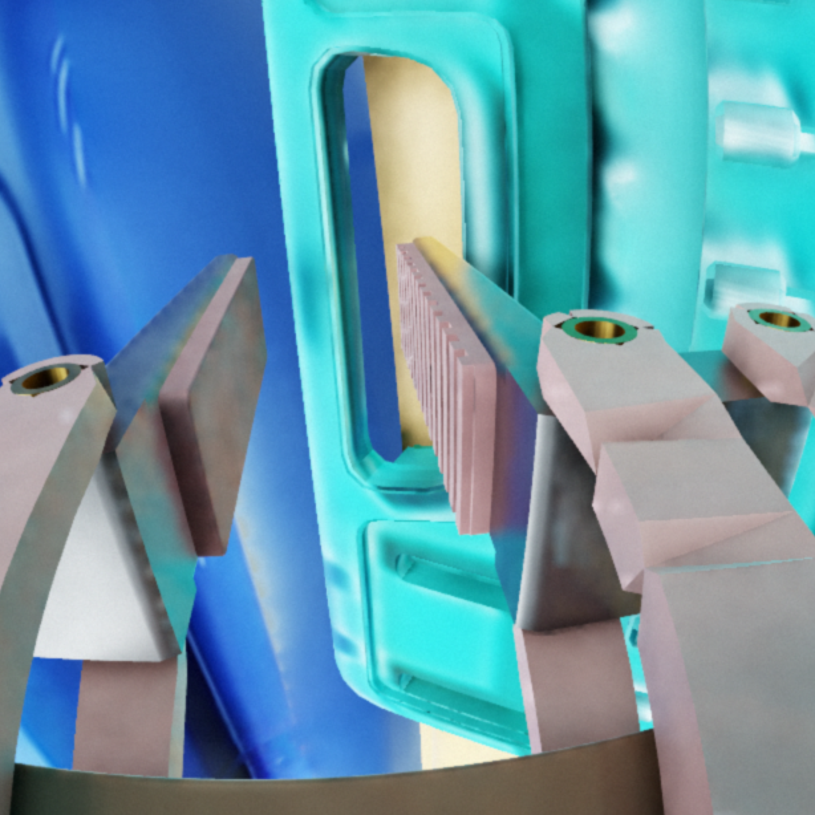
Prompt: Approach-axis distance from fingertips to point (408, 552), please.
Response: About 0.2 in

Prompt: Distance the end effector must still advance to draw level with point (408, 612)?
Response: About 0.2 in

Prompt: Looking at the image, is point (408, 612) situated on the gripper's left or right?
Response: Right

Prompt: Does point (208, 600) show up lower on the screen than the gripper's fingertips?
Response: Yes

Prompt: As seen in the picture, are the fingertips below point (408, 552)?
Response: No

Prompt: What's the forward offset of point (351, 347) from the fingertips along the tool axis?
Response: About 0.5 in

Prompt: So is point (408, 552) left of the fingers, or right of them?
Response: Right

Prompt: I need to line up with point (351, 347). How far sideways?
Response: Right 0.2 in

